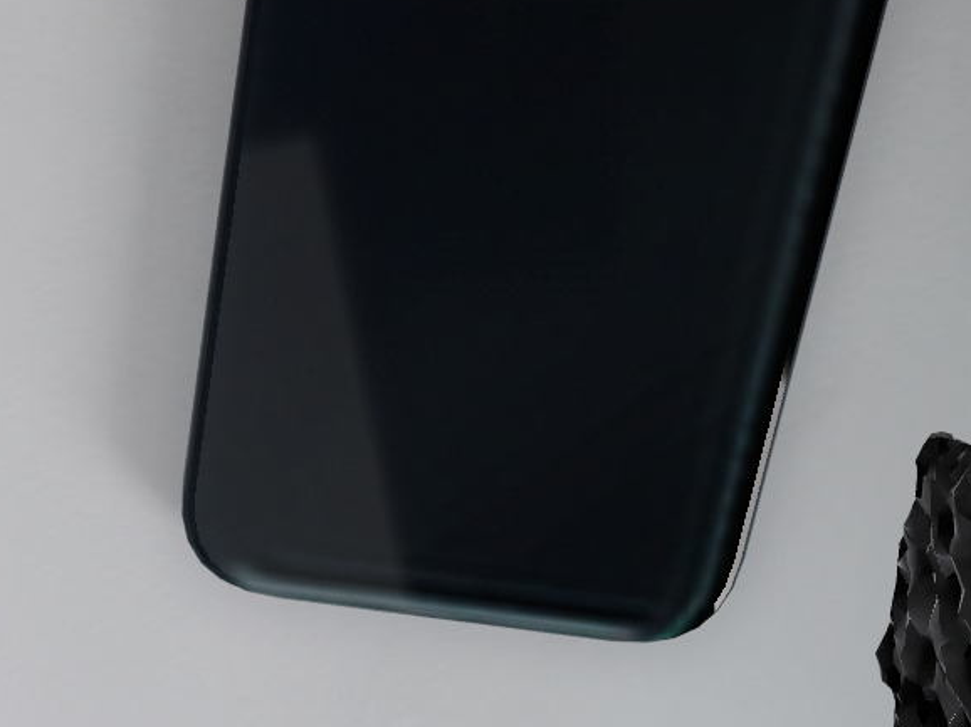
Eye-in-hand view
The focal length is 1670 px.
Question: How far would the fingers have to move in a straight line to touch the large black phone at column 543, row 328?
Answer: It's 11.2 cm.

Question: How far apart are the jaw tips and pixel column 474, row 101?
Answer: 10.8 cm in a straight line.

